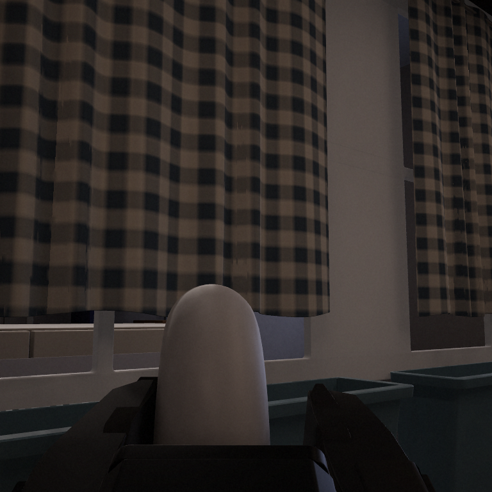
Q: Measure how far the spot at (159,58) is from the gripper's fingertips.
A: Approx. 186mm.
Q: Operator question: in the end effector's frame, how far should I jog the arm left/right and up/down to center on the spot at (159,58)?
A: Left: 39mm, up: 100mm.
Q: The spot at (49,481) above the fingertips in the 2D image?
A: No.
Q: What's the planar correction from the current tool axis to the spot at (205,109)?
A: Left: 17mm, up: 76mm.
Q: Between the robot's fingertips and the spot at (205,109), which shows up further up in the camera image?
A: The spot at (205,109).
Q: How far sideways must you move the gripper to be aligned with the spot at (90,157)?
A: Left: 65mm.
